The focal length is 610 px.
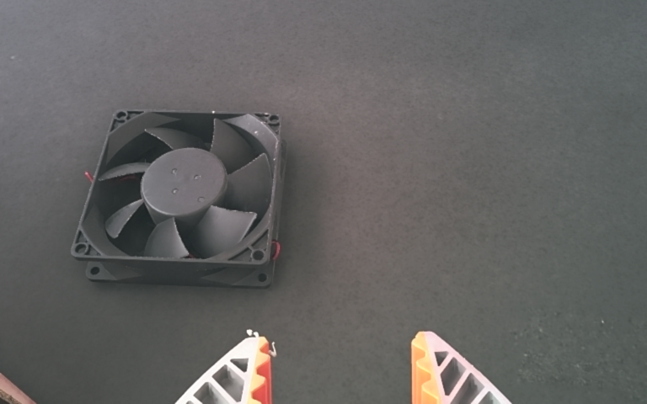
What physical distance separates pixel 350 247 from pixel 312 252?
0.02 metres

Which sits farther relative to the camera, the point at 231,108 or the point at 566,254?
the point at 231,108

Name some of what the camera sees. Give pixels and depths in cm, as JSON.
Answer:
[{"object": "cooling fan", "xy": [174, 187], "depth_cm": 29.8}]

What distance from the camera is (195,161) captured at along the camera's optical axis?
307 millimetres

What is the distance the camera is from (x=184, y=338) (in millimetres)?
281

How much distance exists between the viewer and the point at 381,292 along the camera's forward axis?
29.1 centimetres

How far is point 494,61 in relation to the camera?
379 millimetres

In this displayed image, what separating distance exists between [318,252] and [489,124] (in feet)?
0.42

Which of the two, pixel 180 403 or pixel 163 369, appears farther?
pixel 163 369

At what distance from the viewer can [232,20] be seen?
0.41 m

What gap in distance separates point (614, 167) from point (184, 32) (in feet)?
0.91

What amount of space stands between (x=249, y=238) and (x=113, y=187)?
9.2cm

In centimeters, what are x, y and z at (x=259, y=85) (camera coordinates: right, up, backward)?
(-3.9, 7.1, -37.3)

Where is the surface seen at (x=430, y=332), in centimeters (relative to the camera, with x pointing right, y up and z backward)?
(1.7, -2.1, -9.9)

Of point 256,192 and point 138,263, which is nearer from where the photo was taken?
point 138,263

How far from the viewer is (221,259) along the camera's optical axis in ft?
0.90

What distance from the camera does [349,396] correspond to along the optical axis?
0.26m

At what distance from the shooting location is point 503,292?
11.39 inches
